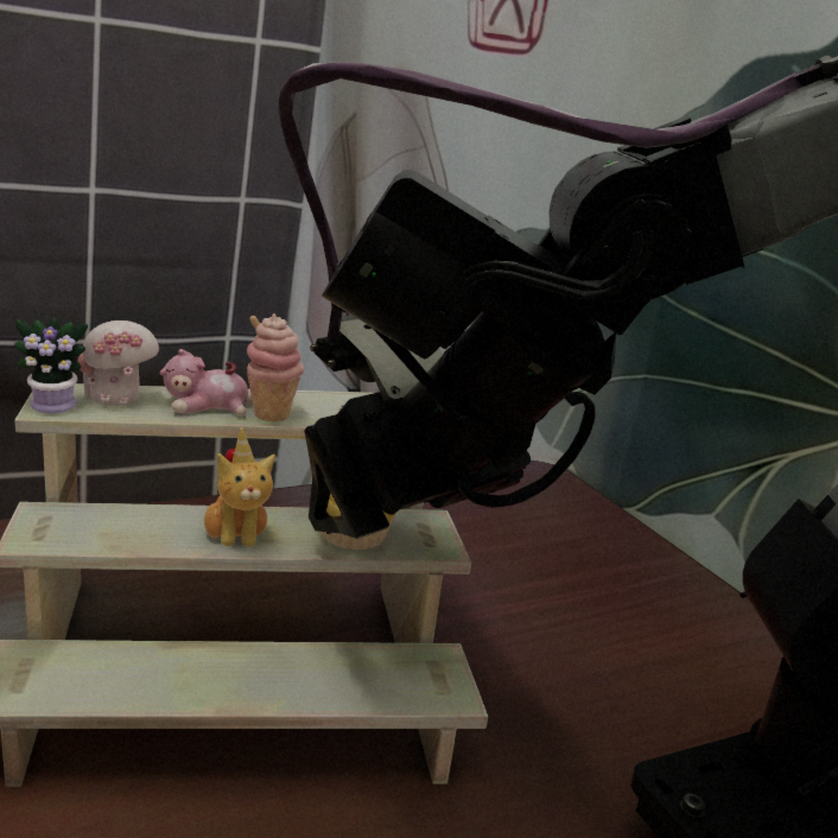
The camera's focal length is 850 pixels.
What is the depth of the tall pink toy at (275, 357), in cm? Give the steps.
True size ≈ 7.2 cm
Opposite edges: (275, 313), (275, 421)
Size in the image = 421 - 313 = 108 px
Distance = focal length · true size / size in the image = 850 · 7.2 / 108 = 56.7 cm
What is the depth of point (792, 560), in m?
0.429
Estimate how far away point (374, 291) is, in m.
0.381
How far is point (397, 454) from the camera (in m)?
0.450
